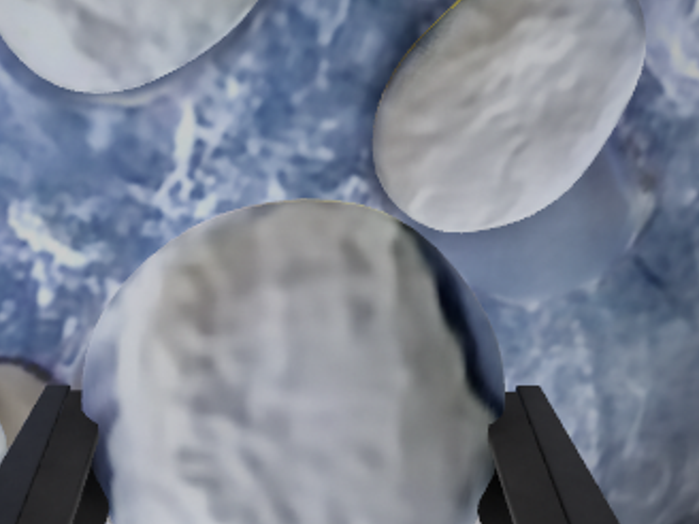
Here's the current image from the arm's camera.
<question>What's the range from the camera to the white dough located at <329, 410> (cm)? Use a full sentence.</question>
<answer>The estimated depth of the white dough located at <329, 410> from the camera is 16.0 cm.</answer>
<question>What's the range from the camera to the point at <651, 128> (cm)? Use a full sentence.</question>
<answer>The estimated depth of the point at <651, 128> from the camera is 33.4 cm.</answer>
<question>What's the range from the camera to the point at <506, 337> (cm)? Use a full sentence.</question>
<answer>The estimated depth of the point at <506, 337> from the camera is 37.1 cm.</answer>
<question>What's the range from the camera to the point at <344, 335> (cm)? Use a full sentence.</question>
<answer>The estimated depth of the point at <344, 335> from the camera is 15.6 cm.</answer>
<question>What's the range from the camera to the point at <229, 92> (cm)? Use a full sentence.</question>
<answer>The estimated depth of the point at <229, 92> from the camera is 30.1 cm.</answer>
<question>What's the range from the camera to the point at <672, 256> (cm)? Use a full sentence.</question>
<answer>The estimated depth of the point at <672, 256> from the camera is 36.4 cm.</answer>
